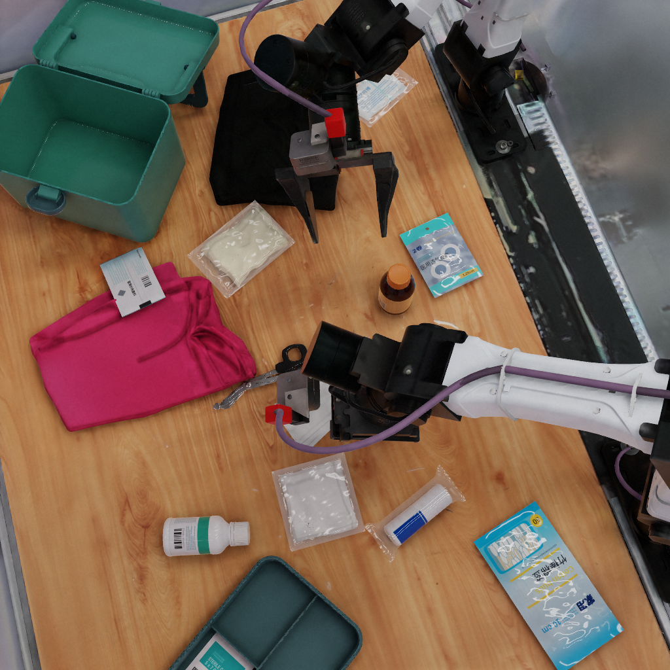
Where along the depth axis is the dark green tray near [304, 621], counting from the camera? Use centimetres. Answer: 96.5 cm
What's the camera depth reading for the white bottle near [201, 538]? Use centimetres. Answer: 95.3 cm
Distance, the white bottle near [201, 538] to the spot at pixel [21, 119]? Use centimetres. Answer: 60.4 cm
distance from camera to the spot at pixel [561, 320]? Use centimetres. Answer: 106.9 cm
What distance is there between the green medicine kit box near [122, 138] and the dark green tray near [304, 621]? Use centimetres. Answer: 70.2 cm
